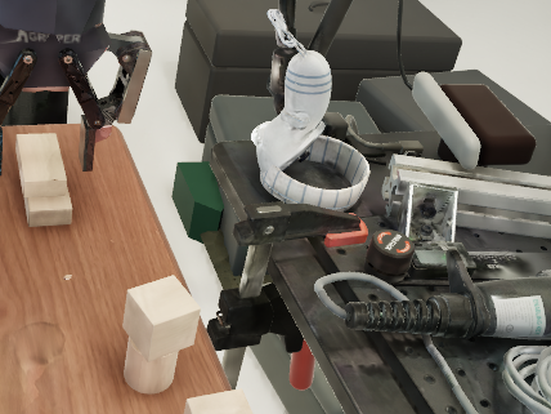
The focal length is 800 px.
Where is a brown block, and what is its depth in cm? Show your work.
Position in the image: (453, 107)
Endpoints: (426, 116), (535, 139)
Span in pixels = √((535 − 426)² + (139 − 116)²) = 111 px
Real span ≈ 9.6 cm
Distance = focal length × real span ÷ span in pixels = 800 × 9.6 ÷ 111 = 69.2 cm
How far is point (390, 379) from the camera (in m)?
0.528
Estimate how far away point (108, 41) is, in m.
0.537
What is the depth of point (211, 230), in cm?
172.9
